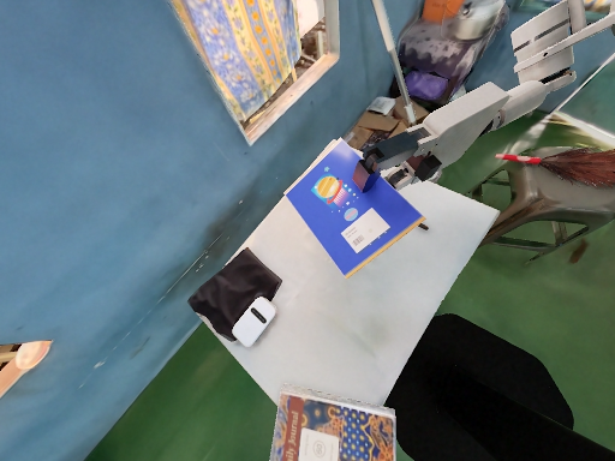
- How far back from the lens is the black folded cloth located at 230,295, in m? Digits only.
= 0.517
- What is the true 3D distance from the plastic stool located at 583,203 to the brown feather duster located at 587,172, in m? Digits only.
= 0.105
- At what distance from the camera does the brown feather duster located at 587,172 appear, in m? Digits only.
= 0.674
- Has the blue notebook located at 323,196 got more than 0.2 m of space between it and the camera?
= Yes
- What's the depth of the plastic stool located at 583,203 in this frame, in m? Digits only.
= 0.676
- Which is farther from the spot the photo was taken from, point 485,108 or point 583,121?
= point 583,121
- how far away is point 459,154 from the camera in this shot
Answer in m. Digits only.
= 0.415
